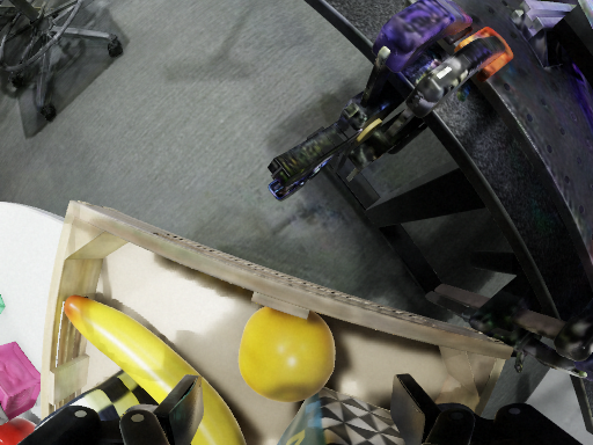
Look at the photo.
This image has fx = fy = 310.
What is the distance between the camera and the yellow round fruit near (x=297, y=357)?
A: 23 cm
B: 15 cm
B: 15 cm
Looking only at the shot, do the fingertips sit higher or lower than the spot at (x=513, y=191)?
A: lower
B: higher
A: lower
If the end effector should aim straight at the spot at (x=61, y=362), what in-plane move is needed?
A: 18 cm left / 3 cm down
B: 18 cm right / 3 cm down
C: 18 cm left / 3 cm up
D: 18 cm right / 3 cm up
A: 18 cm left / 3 cm down
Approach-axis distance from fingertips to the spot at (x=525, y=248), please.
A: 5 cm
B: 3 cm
B: 3 cm
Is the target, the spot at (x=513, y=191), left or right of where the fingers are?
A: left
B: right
B: right
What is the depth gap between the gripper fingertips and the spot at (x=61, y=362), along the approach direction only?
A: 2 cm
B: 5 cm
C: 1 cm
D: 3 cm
B: 5 cm
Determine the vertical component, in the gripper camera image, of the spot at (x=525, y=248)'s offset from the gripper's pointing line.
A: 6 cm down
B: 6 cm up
B: 6 cm up
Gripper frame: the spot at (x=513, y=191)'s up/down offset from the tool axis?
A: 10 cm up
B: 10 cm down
A: 10 cm up
